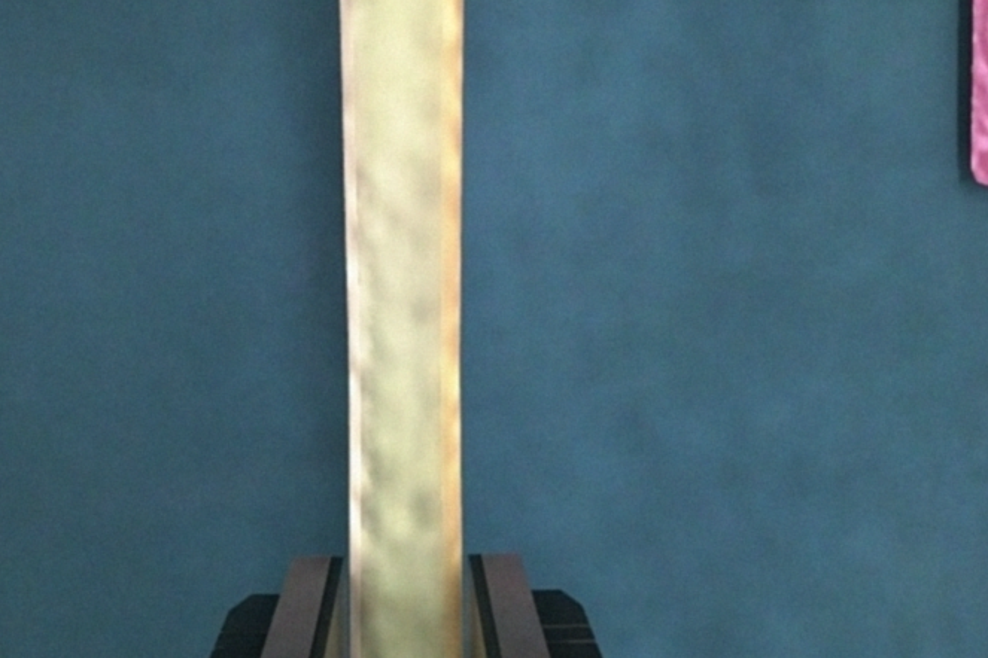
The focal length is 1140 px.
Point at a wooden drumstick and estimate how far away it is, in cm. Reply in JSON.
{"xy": [409, 234], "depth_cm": 13.2}
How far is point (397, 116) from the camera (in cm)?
13.0
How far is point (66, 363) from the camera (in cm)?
19.3
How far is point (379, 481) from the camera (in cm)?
13.6
